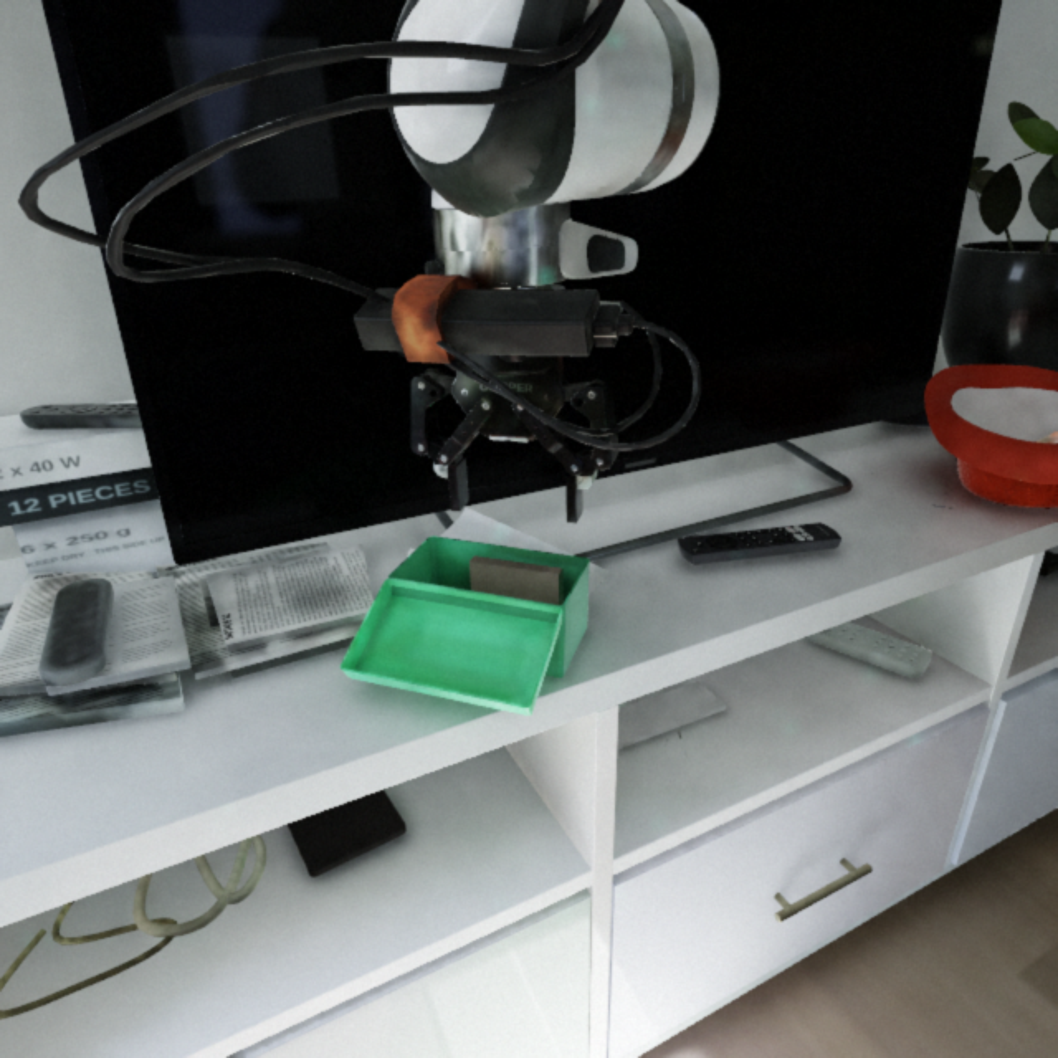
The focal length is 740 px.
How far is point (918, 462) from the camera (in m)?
0.94
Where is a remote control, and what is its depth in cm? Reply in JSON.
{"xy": [48, 420], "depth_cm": 64.4}
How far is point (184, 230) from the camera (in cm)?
55.0
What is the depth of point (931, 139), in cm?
85.8
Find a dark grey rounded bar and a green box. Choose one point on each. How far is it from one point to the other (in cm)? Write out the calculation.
Dark grey rounded bar: at (61, 657), depth: about 50.4 cm
Green box: at (430, 602), depth: about 55.6 cm
Difference in the image plane: about 24.5 cm
Depth difference = 55.6 - 50.4 = 5.2 cm
Straight-line distance = sqrt(difference in the image plane^2 + depth difference^2) = sqrt(24.5^2 + 5.2^2) = 25.0 cm
